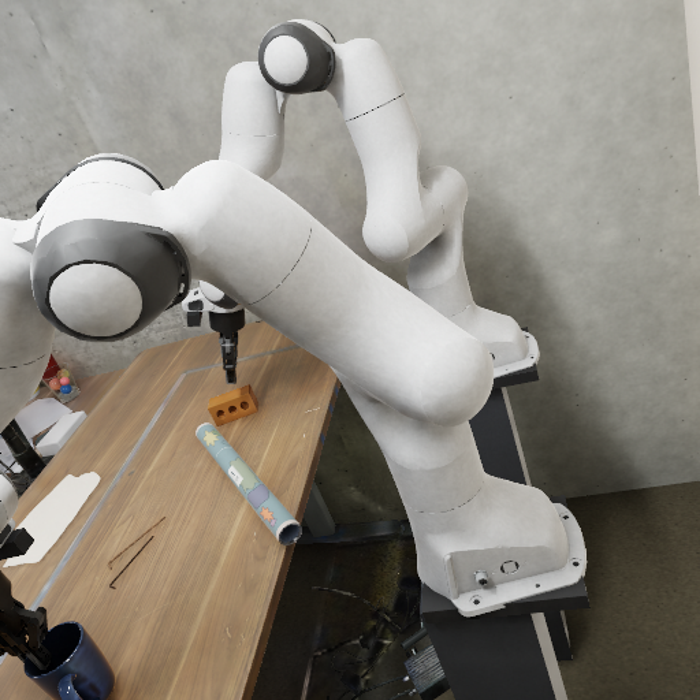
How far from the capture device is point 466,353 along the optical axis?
0.611 meters

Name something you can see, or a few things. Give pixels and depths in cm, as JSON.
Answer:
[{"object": "orange-brown block", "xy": [224, 414], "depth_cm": 143.5}, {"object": "blue wrapping paper roll", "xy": [211, 442], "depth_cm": 131.0}, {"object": "clear cup", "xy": [67, 393], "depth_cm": 197.3}, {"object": "white cloth", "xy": [51, 516], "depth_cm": 133.3}]

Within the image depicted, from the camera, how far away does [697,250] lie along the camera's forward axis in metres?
1.605

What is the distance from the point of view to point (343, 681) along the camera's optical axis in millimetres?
1738

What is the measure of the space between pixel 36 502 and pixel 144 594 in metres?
0.521

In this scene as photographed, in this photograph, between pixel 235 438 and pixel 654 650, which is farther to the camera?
pixel 654 650

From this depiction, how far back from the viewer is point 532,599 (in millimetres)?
774

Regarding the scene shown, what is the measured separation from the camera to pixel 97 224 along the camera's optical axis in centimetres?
48.3

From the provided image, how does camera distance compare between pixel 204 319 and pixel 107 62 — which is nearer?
pixel 107 62

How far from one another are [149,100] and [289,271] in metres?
1.282

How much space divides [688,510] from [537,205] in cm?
103.1

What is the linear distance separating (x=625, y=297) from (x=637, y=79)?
54.5cm

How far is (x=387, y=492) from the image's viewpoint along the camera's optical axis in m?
2.182

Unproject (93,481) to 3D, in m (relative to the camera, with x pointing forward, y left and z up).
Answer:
(1.397, 0.565, -0.291)

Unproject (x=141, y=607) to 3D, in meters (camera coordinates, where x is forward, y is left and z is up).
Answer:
(1.015, 0.334, -0.412)

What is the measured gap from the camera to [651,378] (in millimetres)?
1807

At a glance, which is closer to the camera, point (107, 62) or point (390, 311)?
point (390, 311)

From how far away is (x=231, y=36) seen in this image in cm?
151.2
